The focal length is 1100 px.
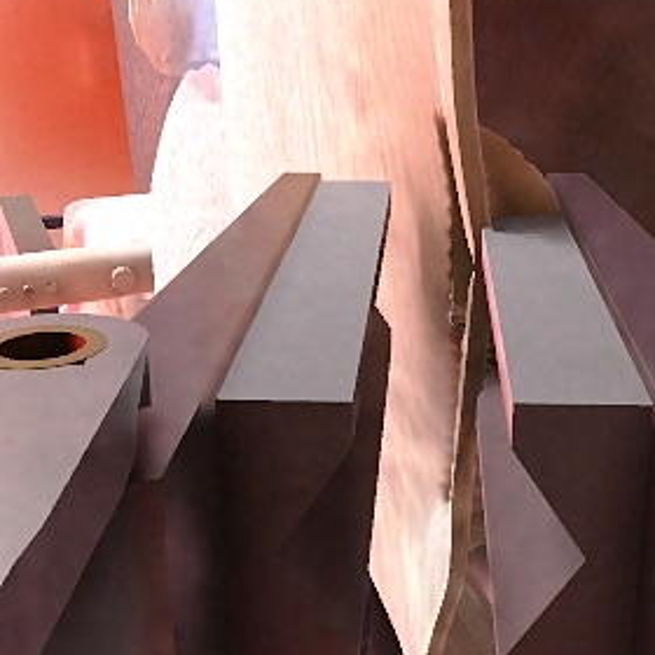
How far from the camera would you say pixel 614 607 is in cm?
6.3

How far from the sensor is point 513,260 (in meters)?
0.09

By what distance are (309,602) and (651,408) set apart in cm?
2.3

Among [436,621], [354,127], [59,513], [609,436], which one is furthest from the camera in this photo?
[354,127]

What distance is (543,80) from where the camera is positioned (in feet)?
0.88

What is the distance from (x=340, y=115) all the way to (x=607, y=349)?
0.09m

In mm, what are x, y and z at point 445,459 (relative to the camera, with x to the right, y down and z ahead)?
(13, 15, 121)

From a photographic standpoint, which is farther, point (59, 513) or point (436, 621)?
point (436, 621)

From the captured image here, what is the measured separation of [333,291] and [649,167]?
17.1 centimetres

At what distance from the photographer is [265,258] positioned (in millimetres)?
85

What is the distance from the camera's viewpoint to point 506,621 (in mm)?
67

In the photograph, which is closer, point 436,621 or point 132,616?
point 132,616

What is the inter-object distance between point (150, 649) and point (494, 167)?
0.06 meters

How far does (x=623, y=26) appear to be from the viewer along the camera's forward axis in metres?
0.23

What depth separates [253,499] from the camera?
6.2 centimetres

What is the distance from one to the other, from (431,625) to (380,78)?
0.06m

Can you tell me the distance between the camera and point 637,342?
0.215ft

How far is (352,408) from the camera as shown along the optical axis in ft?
0.20

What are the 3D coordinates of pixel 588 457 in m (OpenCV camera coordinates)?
(0.014, 0.007, 0.060)

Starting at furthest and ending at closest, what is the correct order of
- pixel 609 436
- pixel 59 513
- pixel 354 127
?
pixel 354 127, pixel 609 436, pixel 59 513

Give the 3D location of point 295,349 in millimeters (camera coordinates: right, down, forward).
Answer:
(-2, 1, 68)
